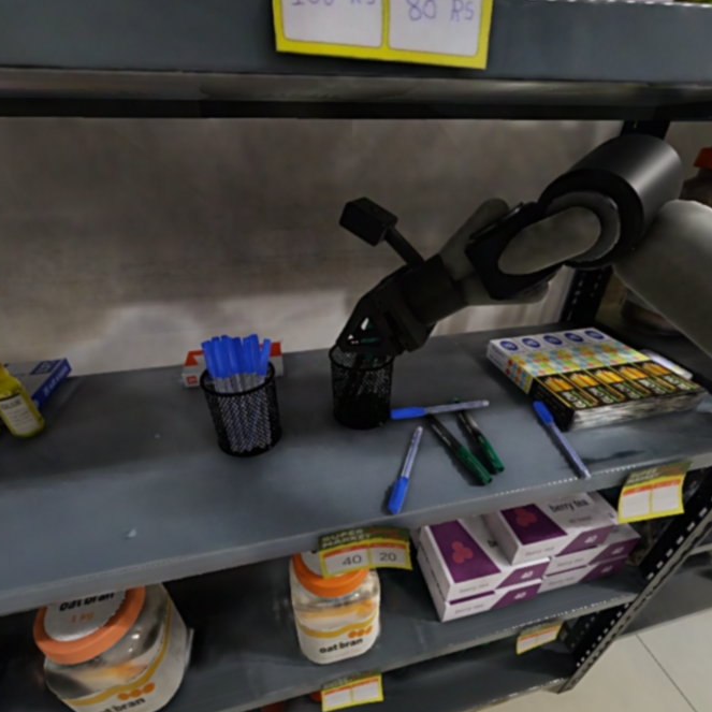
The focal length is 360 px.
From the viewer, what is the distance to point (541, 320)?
2.863ft

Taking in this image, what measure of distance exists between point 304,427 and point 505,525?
1.260 feet

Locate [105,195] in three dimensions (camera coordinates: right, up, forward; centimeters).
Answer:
(-37.9, 23.5, 56.2)

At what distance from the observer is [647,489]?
44.4cm

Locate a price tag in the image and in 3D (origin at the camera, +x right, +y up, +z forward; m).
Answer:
[379, 552], at (0.026, -0.219, 0.383)

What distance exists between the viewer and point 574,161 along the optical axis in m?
0.709

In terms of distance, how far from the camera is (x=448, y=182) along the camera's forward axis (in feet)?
2.205

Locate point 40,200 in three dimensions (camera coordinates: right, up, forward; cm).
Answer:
(-46.6, 22.3, 54.6)

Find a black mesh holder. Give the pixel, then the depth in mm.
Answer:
[362,424], 490 mm

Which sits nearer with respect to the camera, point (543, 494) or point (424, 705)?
point (543, 494)

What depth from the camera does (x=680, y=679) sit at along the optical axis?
3.026 feet

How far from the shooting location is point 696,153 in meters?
0.759

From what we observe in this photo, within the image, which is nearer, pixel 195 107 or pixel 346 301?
pixel 195 107

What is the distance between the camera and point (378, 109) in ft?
1.715

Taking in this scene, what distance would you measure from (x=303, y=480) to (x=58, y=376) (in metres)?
0.465

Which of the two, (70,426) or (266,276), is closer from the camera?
(70,426)

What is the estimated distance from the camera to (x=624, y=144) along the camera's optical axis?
0.737 feet

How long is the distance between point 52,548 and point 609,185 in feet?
1.744

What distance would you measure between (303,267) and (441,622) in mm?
679
